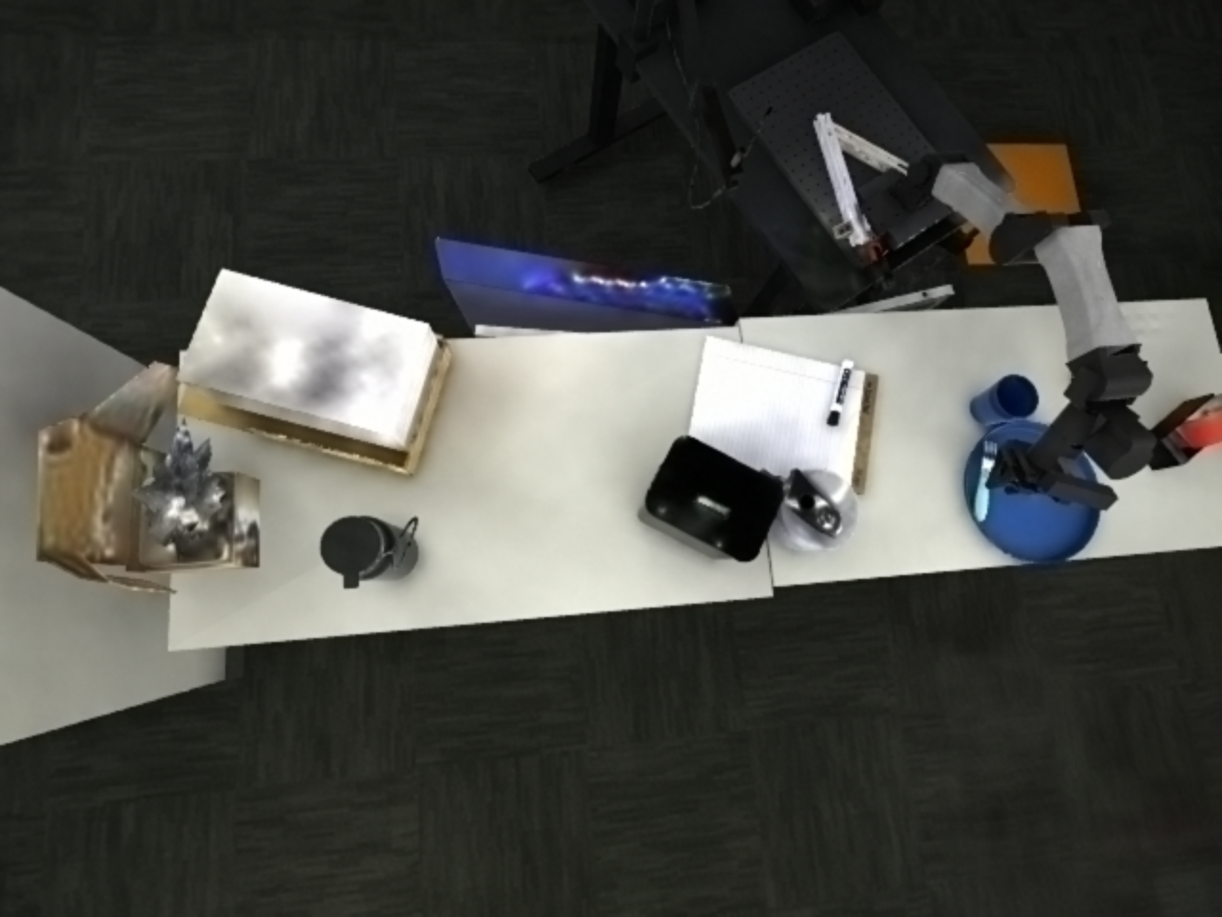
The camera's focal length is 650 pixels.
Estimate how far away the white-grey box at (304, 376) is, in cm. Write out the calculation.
Physical size ≈ 19.2 cm
Opposite edges: (293, 421), (326, 296)
Size in pixels = √((326 - 293)² + (421 - 296)²) = 129 px
Distance = focal length × physical size / size in pixels = 650 × 19.2 / 129 = 96.7 cm
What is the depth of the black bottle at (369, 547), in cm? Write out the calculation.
Physical size ≈ 8.2 cm
Opposite edges: (369, 515), (369, 580)
Size in pixels = 580 - 515 = 65 px
Distance = focal length × physical size / size in pixels = 650 × 8.2 / 65 = 82.0 cm
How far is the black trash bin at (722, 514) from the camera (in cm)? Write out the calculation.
Physical size ≈ 17.7 cm
Opposite edges: (655, 474), (769, 531)
Size in pixels = √((769 - 655)² + (531 - 474)²) = 127 px
Distance = focal length × physical size / size in pixels = 650 × 17.7 / 127 = 90.6 cm
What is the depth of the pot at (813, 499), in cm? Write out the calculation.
Physical size ≈ 12.9 cm
Opposite edges: (803, 468), (831, 550)
Size in pixels = √((831 - 803)² + (550 - 468)²) = 87 px
Distance = focal length × physical size / size in pixels = 650 × 12.9 / 87 = 96.4 cm
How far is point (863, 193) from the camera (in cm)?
129.4
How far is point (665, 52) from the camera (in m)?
1.353
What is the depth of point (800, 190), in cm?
130.7
